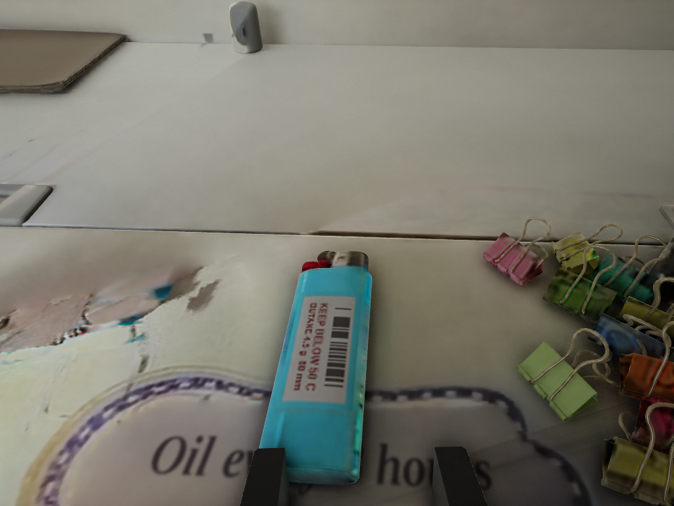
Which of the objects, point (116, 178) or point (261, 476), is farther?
point (116, 178)

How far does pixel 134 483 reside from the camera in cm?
11.7

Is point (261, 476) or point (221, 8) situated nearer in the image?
point (261, 476)

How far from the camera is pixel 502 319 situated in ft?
0.51

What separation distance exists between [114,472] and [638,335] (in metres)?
0.15

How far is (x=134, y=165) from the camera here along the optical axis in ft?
0.76

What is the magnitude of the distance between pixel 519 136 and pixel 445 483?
8.16 inches

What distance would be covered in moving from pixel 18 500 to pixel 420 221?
6.36 inches

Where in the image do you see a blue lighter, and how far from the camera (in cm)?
(296, 411), 11.9 cm

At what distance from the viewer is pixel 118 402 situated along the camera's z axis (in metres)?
0.13

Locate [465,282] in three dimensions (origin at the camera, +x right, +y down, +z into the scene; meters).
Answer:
(0.047, 0.011, 0.169)

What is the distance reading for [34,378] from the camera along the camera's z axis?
0.14 meters

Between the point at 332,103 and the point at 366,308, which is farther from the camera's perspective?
the point at 332,103

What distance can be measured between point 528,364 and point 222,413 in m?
0.09

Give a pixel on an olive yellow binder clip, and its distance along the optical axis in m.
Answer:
(625,471), 0.113 m

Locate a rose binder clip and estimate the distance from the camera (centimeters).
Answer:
[526, 265], 16.5 centimeters

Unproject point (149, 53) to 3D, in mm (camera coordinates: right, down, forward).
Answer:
(-144, -153, 349)

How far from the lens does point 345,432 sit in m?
0.11

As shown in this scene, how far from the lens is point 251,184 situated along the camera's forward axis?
219mm

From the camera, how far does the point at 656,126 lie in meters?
0.26

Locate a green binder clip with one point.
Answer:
[580, 296]
